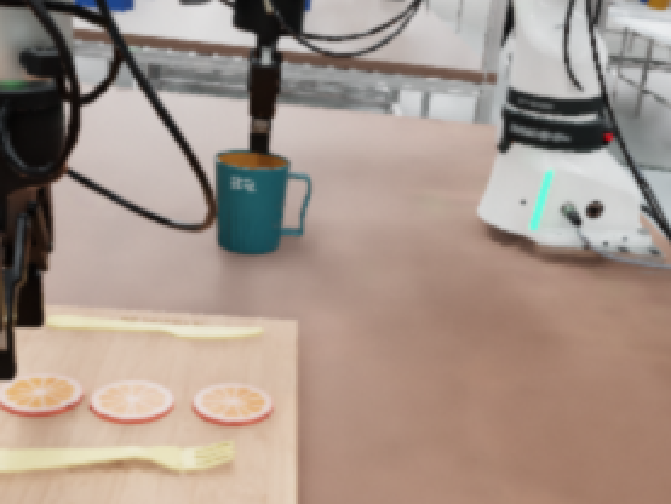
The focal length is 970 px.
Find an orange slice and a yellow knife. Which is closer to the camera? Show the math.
Orange slice: at (146, 403), depth ≈ 68.7 cm
Yellow knife: at (231, 335), depth ≈ 80.9 cm
Compare the depths: 68.7 < 80.9
Closer to the camera: orange slice
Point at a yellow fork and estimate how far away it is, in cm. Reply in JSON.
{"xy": [30, 456], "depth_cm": 60.8}
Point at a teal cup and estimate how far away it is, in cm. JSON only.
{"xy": [245, 197], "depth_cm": 102.1}
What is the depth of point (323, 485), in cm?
65.9
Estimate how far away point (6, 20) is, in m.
0.508
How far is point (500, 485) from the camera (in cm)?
68.6
